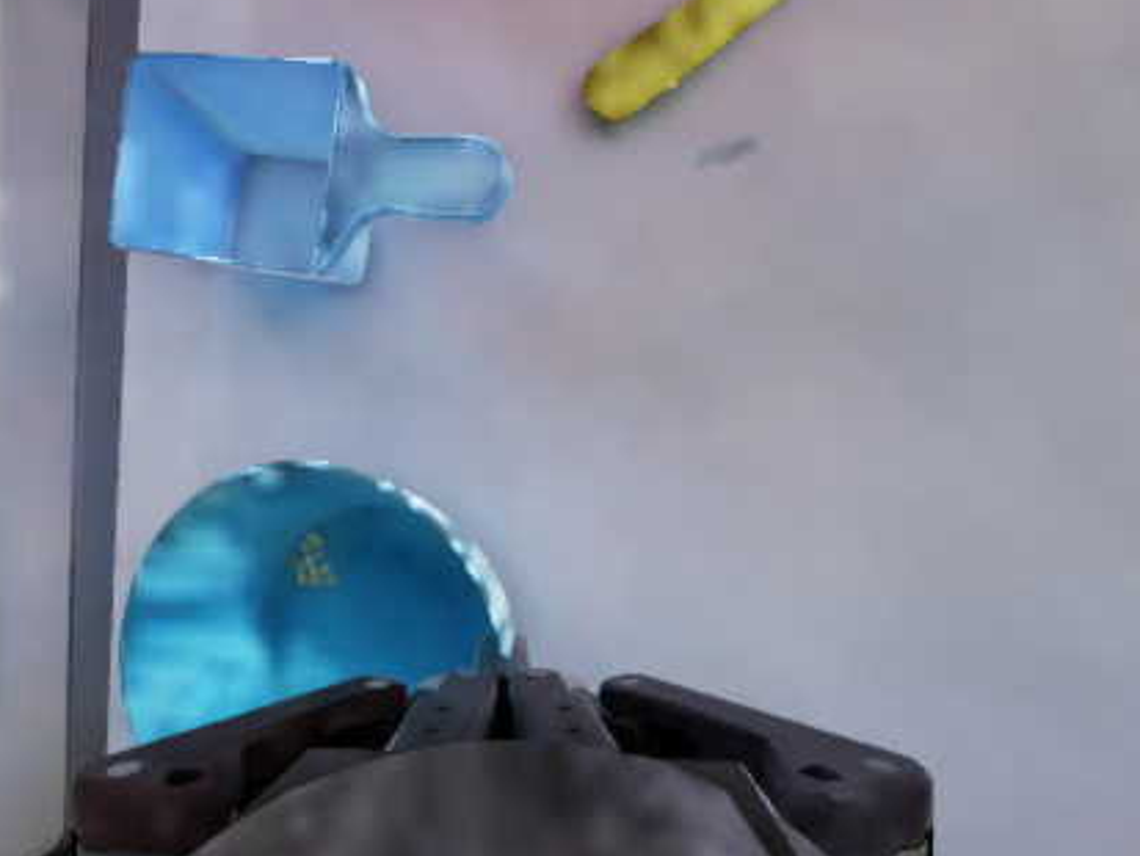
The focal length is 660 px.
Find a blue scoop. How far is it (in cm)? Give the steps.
Location: (310, 100)
Edge pixels: (301, 278), (328, 59)
Apparent span = √((328 - 301)² + (278 - 59)²) = 221 px
Actual span ≈ 6.3 cm
Depth = focal length × actual span / apparent span = 660 × 6.3 / 221 = 18.8 cm
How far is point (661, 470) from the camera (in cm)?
21.0
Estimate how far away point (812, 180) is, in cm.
19.8
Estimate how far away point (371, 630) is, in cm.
22.8
